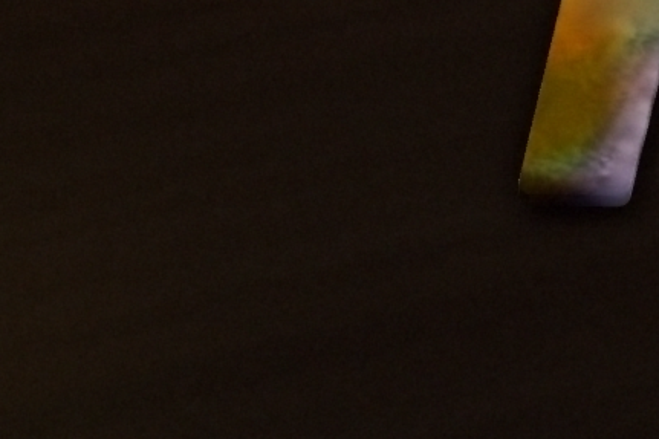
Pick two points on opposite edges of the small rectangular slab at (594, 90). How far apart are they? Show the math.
True size ≈ 3.4 cm
Edges: (542, 78), (652, 105)
Size in pixels = √((652 - 542)² + (105 - 78)²) = 113 px
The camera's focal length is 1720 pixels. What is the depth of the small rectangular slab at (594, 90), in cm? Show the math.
Depth = focal length × true size / size in pixels = 1720 × 3.4 / 113 = 51.8 cm
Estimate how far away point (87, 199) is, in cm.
49.7
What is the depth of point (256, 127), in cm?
51.3
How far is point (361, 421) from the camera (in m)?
0.447
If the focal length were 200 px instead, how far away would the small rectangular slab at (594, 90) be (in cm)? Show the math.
Depth = focal length × true size / size in pixels = 200 × 3.4 / 113 = 6.0 cm
